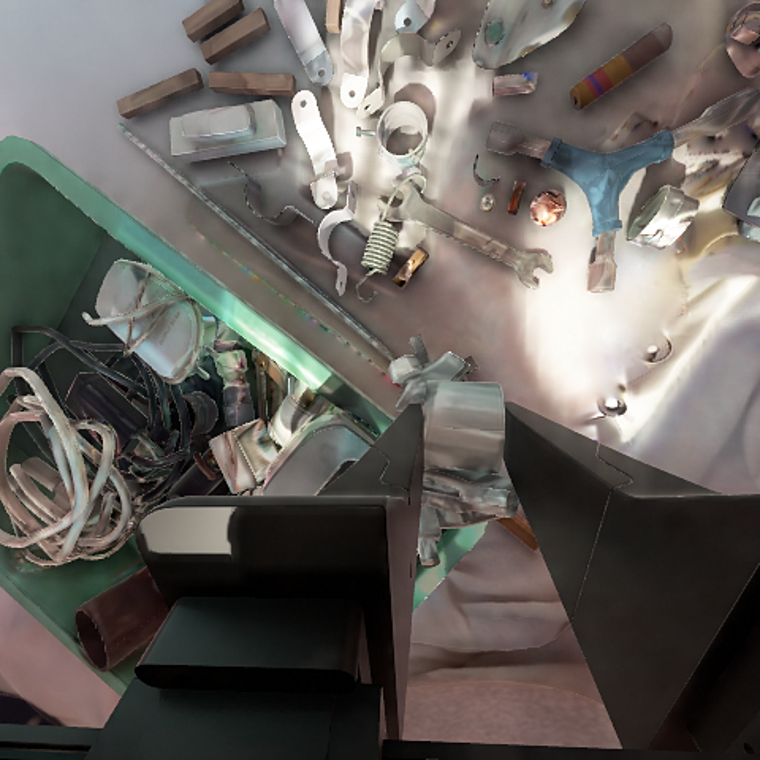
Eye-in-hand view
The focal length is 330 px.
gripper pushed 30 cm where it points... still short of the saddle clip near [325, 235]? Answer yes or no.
No.

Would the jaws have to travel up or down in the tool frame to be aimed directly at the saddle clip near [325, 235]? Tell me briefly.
The gripper should go up.

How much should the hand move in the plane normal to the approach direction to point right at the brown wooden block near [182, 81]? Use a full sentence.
Move the gripper 17.7 cm to the left and 15.6 cm up.

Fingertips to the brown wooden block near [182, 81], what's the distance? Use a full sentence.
The distance from the fingertips to the brown wooden block near [182, 81] is 30.9 cm.

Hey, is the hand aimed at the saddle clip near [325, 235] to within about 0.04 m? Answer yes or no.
No.

